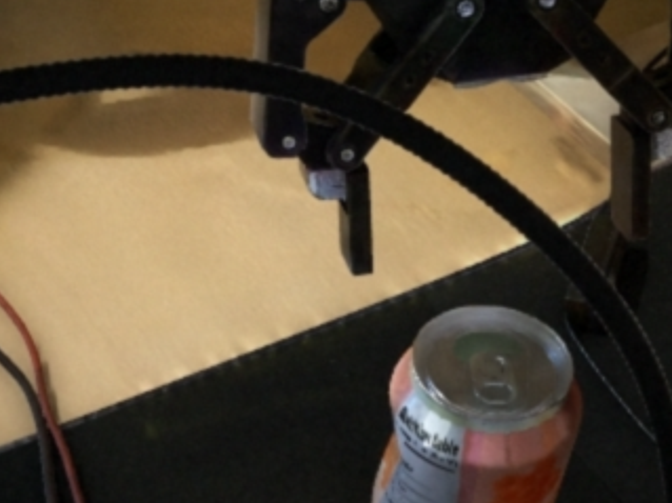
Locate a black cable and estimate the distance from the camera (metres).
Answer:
(3, 356), 0.805 metres

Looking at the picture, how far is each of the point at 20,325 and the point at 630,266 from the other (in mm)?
267

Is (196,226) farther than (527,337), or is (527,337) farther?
(196,226)

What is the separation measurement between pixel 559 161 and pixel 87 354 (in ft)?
0.818

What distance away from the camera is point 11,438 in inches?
30.57

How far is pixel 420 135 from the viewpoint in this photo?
0.423m

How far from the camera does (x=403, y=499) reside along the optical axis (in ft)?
2.135

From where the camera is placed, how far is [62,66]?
402mm

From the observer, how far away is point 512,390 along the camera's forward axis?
63.1 cm

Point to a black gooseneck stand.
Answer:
(462, 165)

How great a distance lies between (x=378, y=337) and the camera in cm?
81.8

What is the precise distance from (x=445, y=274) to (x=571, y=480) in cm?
13.2

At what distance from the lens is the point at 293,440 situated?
2.535 feet

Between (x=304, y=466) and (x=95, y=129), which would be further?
(x=95, y=129)

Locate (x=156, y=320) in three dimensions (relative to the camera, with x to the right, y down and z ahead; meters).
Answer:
(-0.077, 0.030, 0.829)

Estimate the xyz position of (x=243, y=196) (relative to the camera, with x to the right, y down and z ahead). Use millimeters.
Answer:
(-43, -25, 892)

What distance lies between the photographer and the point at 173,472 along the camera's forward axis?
29.88 inches

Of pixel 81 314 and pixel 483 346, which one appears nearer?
pixel 483 346

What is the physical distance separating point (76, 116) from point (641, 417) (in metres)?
0.322
